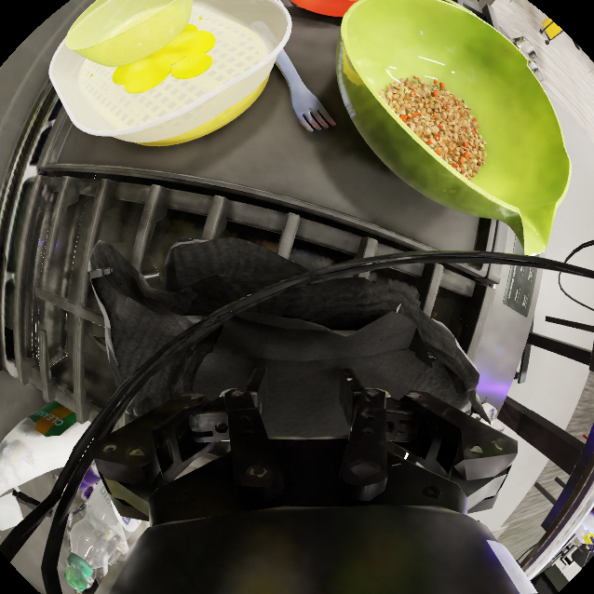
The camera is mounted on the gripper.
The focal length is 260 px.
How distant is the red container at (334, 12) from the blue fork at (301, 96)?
119 mm.
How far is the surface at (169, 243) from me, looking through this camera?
247 mm.
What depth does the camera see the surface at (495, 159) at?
166 mm.
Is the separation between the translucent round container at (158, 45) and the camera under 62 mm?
No.
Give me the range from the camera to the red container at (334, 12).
148 mm.
